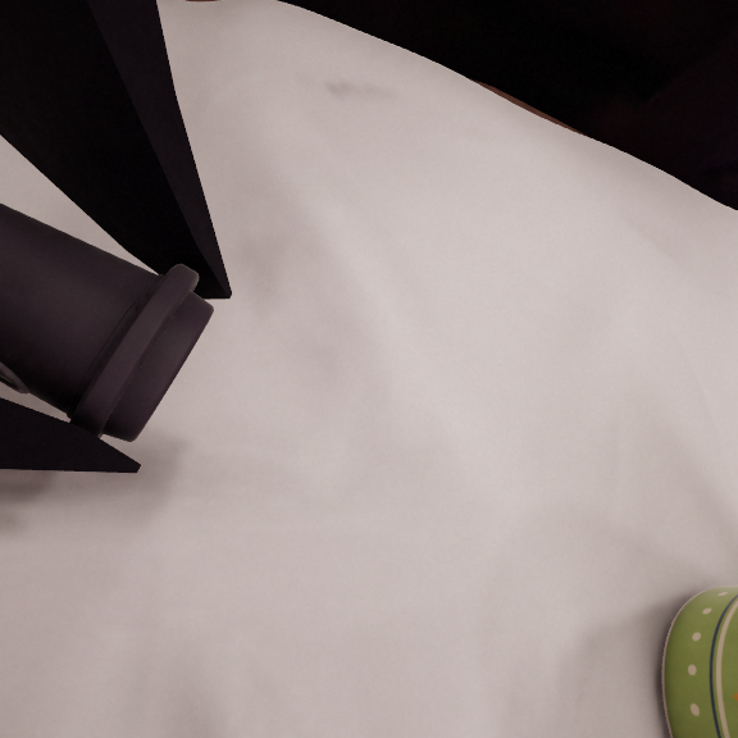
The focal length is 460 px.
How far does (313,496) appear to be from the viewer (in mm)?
135

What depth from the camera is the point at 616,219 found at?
24.6cm

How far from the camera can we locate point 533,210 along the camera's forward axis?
0.748ft

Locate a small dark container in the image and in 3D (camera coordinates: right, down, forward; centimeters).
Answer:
(99, 305), at (-4.2, -1.0, 7.2)

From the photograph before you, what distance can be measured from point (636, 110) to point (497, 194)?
5.56 inches

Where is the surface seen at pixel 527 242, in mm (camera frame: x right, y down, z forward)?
(77, -62, 222)

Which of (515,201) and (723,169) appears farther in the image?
(723,169)

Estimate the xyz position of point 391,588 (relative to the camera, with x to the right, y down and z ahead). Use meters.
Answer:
(0.007, 0.063, 0.136)

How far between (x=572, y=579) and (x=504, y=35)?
29.2 cm

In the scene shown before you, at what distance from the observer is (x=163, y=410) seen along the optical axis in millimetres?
139

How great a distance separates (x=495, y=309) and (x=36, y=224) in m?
0.165

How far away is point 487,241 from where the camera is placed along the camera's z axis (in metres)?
0.213

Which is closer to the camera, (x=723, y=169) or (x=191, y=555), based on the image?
(x=191, y=555)

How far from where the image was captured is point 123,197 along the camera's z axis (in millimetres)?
80

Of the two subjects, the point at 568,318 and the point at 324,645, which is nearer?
the point at 324,645

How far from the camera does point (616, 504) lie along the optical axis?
174 millimetres

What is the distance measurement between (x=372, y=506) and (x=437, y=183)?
149 mm

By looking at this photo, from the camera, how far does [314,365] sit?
156mm
